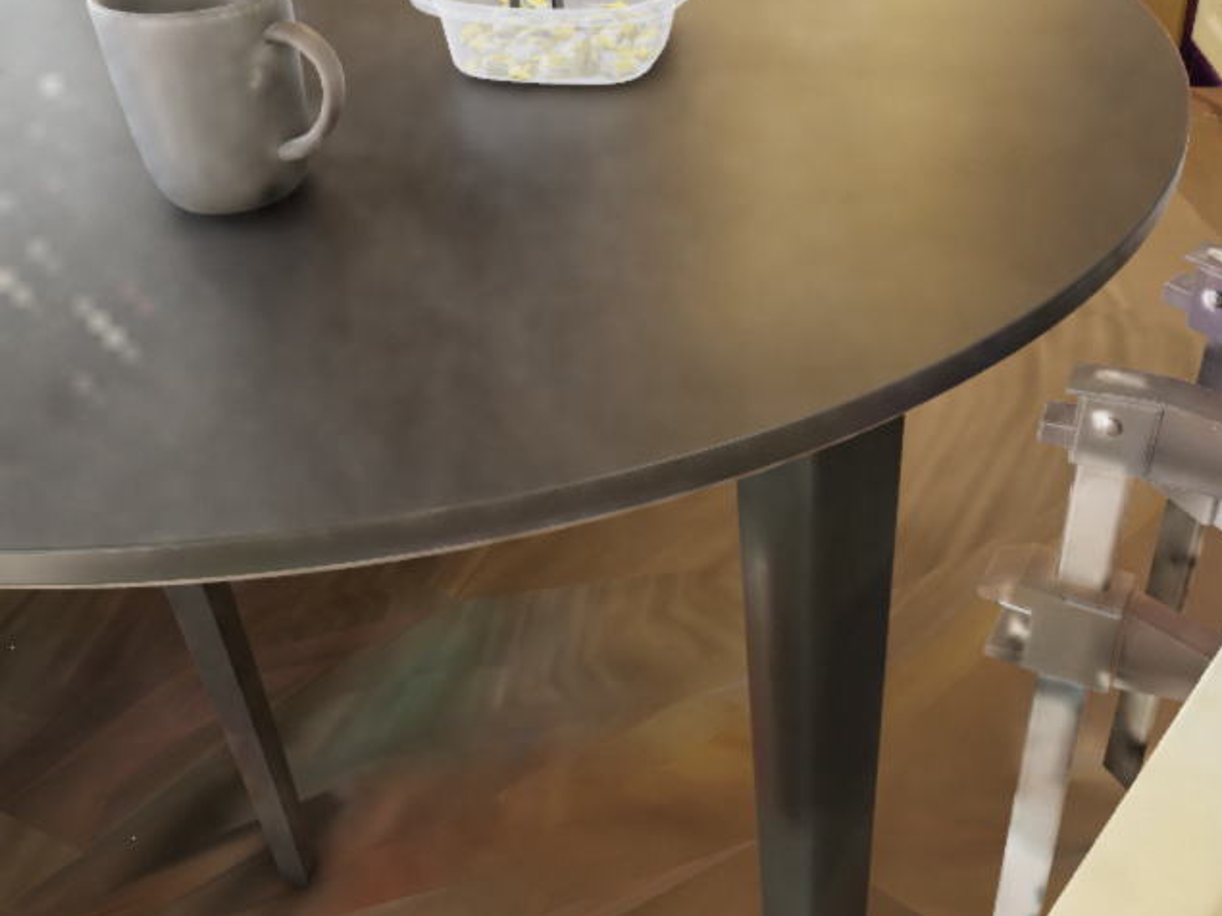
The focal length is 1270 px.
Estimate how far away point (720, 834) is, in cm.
117.9
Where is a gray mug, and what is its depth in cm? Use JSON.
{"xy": [203, 72], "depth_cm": 58.6}
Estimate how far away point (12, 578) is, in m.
0.438
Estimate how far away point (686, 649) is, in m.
1.370
